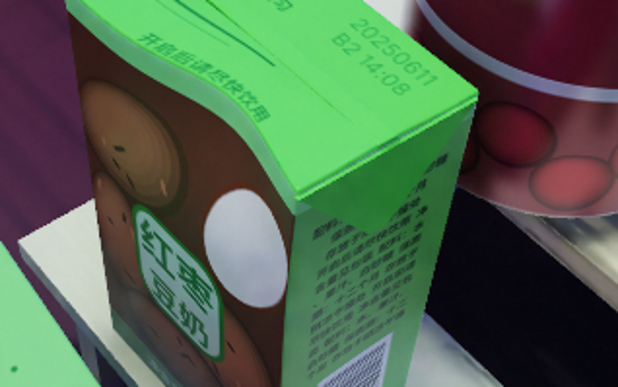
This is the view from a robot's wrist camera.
Can you tell me whether the surface at (393,335) or the green drink carton near (331,123) is closer to the camera? -> green drink carton near (331,123)
What distance is the surface at (103,6) from the camera at (centimetres)? Roughly is fine. Just the number. -> 20
Tell me if the surface at (502,265) is farther away than the surface at (74,18). Reply YES or NO. -> YES.
With the surface at (82,28) as zero, what's the depth of the surface at (135,246) (centimetres)? Roughly is fine. Just the number. -> 3
